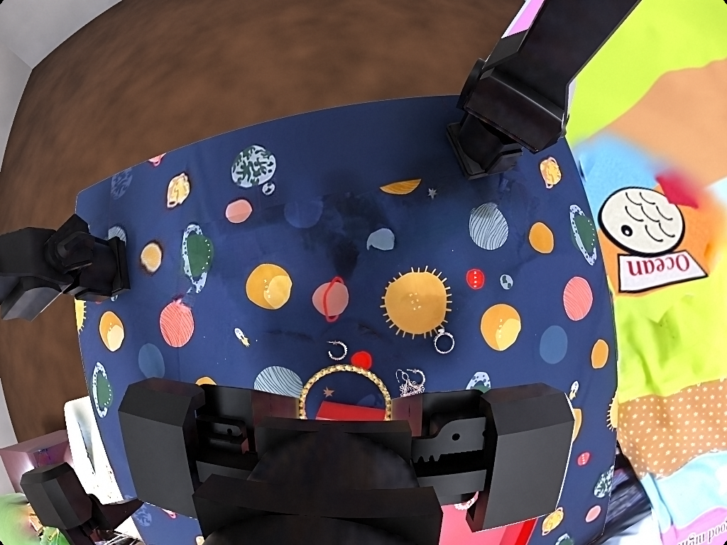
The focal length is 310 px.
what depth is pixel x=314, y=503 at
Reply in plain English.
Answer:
The z-distance from the camera to pixel x=314, y=503 is 1.9 in.
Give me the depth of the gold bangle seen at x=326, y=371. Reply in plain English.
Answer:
The gold bangle seen at x=326, y=371 appears at a camera distance of 7.2 in.
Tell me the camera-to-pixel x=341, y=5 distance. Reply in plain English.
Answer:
Pixel x=341, y=5 lies at roughly 38.4 in from the camera.
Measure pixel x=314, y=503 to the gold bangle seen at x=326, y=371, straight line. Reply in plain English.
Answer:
In the real scene, pixel x=314, y=503 and the gold bangle seen at x=326, y=371 are separated by 5.4 in, point to point.
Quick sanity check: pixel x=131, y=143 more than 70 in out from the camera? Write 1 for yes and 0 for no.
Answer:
0
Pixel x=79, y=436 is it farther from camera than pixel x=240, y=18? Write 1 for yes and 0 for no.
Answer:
0
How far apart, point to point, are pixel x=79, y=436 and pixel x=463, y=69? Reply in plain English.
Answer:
Between pixel x=79, y=436 and pixel x=463, y=69, the distance is 66.5 in.
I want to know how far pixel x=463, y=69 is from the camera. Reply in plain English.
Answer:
Pixel x=463, y=69 sits 36.5 in from the camera.
